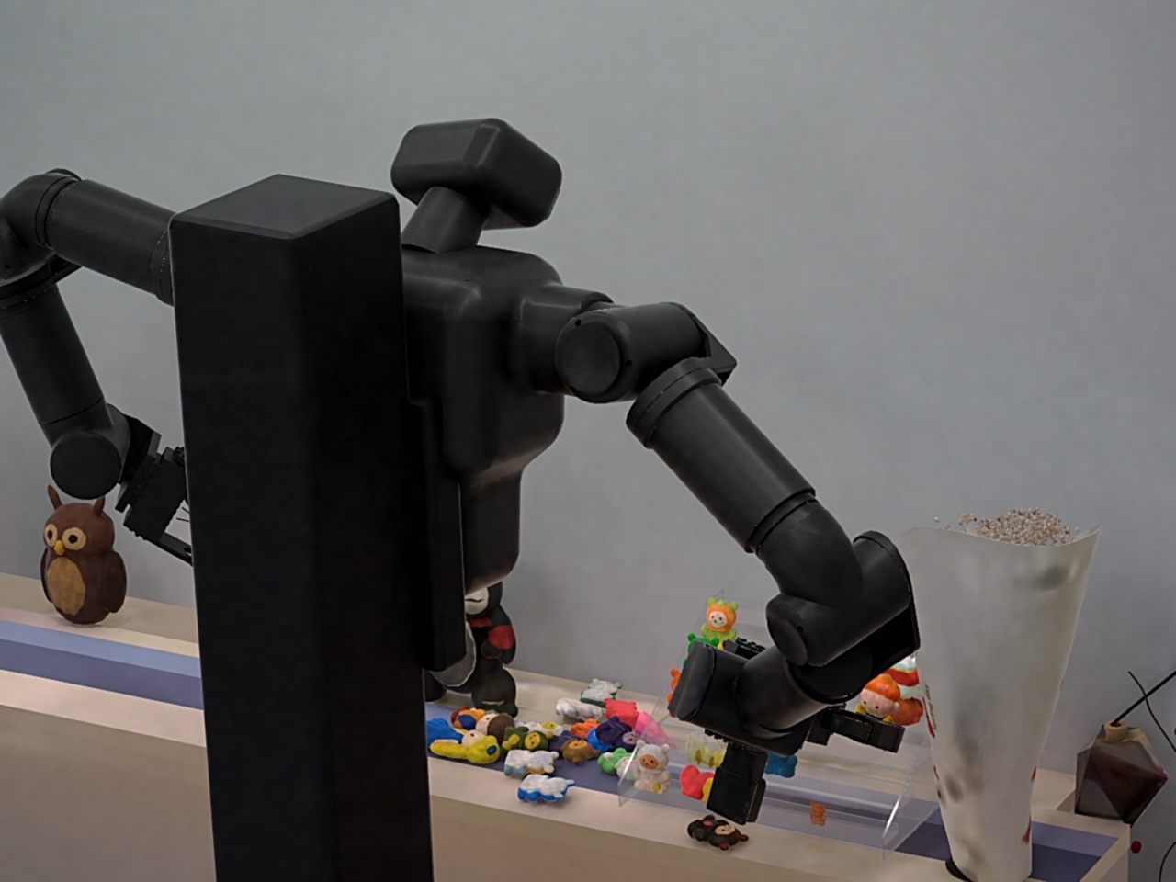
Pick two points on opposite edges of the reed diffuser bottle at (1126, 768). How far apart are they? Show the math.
True span ~ 9.2 cm
Endpoints: (1089, 740), (1158, 792)
Apparent span = sqrt((1158 - 1089)**2 + (792 - 740)**2) = 86 px
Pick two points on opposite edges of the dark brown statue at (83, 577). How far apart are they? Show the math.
True span ~ 14.8 cm
Endpoints: (83, 502), (83, 624)
Apparent span = 624 - 502 = 122 px
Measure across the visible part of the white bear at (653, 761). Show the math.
True span ~ 5.1 cm
Endpoints: (649, 791), (656, 745)
Apparent span = sqrt((656 - 649)**2 + (791 - 745)**2) = 47 px
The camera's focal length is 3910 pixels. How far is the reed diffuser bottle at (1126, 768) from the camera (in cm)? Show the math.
Distance from the camera = focal length * true span / apparent span = 3910 * 9.2 / 86 = 418.3 cm
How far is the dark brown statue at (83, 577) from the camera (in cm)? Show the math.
Distance from the camera = focal length * true span / apparent span = 3910 * 14.8 / 122 = 474.3 cm
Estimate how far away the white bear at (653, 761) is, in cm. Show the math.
Distance from the camera = focal length * true span / apparent span = 3910 * 5.1 / 47 = 424.3 cm
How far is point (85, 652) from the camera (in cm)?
455.4
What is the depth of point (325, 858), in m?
3.605
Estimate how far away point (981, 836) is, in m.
3.886
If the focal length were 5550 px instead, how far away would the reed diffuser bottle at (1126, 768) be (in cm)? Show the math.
Distance from the camera = focal length * true span / apparent span = 5550 * 9.2 / 86 = 593.7 cm
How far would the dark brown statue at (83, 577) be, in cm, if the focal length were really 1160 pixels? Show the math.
Distance from the camera = focal length * true span / apparent span = 1160 * 14.8 / 122 = 140.7 cm
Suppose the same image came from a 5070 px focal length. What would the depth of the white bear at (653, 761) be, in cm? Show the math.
Distance from the camera = focal length * true span / apparent span = 5070 * 5.1 / 47 = 550.1 cm
